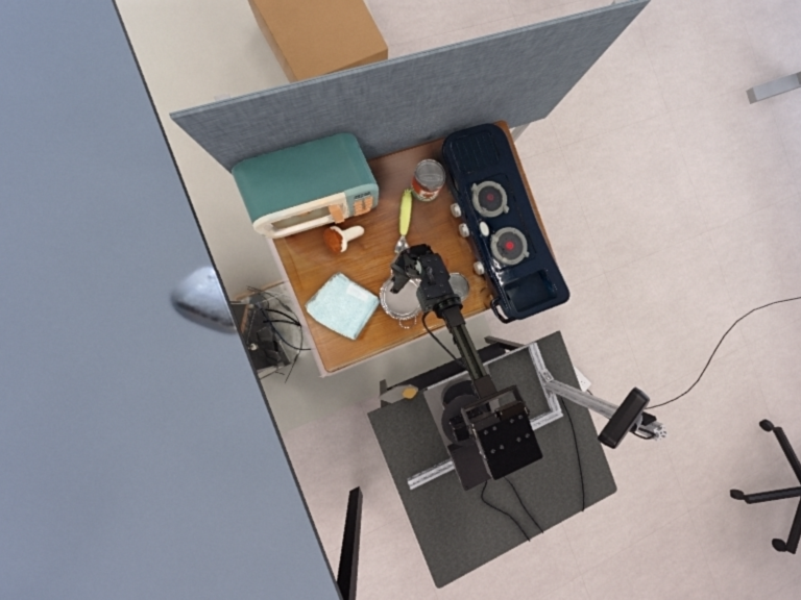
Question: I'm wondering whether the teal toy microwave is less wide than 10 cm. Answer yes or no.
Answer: No.

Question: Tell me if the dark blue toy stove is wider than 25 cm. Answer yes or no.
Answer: No.

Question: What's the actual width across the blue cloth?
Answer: ~12.0 cm.

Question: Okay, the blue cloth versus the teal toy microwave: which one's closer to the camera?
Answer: The teal toy microwave.

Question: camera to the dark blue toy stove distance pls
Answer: ~83.9 cm.

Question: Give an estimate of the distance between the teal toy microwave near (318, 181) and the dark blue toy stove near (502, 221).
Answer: ~39.5 cm.

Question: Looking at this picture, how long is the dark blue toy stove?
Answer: ~44.4 cm.

